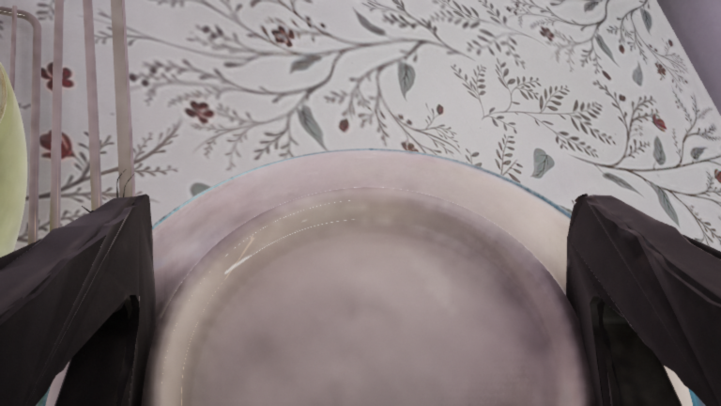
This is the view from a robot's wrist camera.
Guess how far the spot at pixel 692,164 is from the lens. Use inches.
Around 26.1 in.
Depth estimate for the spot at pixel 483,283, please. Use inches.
Around 4.3 in.
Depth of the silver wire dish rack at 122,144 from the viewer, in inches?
Around 10.3 in.
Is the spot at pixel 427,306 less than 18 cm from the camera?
Yes.
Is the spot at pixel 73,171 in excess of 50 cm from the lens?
No.
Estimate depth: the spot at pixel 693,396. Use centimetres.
Around 11.0 cm.
